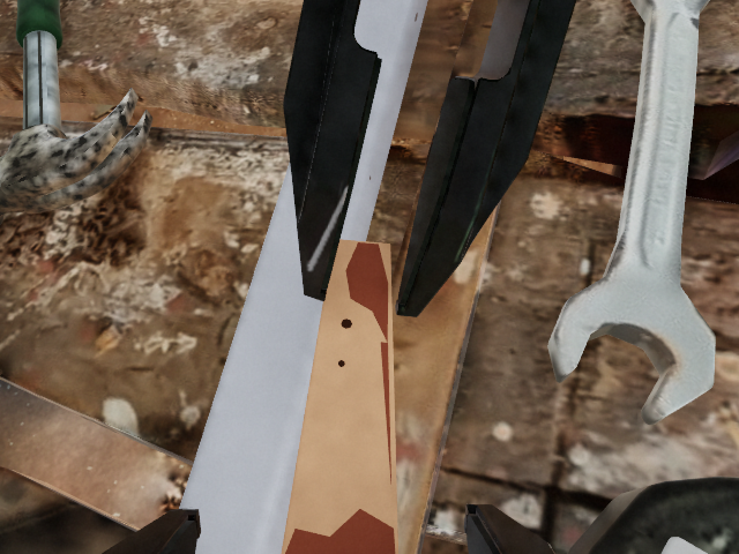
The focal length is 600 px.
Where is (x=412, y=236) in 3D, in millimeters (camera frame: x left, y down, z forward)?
(-10, -9, 137)

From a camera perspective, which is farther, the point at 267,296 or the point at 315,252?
the point at 267,296

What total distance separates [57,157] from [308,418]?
0.231 m

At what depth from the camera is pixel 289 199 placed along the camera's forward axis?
243 mm

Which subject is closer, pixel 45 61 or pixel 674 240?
pixel 674 240

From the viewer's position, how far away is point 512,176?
11.9cm

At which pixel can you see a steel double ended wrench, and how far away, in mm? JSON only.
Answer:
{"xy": [651, 323], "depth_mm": 207}

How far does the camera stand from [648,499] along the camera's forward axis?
0.517ft

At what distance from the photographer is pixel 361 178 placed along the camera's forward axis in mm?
242

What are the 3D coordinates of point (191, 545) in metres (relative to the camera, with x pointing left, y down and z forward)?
(0.030, 0.045, 0.101)

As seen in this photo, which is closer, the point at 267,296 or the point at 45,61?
the point at 267,296

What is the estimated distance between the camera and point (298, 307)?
21.8 centimetres

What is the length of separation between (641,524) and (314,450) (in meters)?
0.097

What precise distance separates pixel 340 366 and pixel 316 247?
0.025 m

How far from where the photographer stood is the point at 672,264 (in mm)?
217

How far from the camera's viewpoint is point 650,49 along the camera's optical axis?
0.270 meters

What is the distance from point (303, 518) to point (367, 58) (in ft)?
0.266

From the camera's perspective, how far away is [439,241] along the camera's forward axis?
0.120 metres
